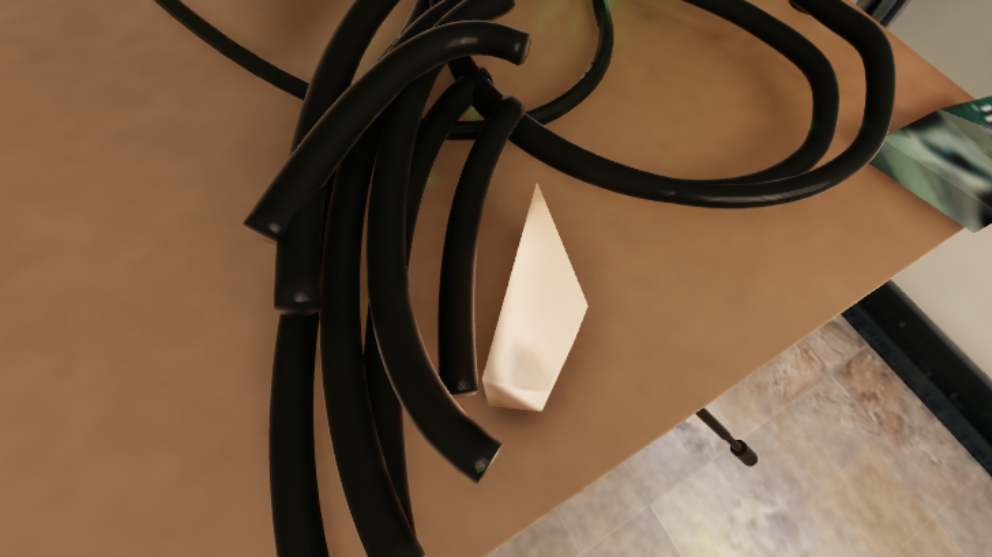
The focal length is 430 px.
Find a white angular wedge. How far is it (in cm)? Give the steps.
Pixel: (540, 328)
Endpoints: (506, 292), (584, 314)
Size in the image = √((584 - 506)² + (314 - 292)²) = 81 px
Physical size ≈ 2.2 cm
Depth = focal length × physical size / size in the image = 430 × 2.2 / 81 = 11.7 cm
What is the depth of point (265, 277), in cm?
15.2
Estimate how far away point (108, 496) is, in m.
0.120
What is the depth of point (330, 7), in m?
0.214
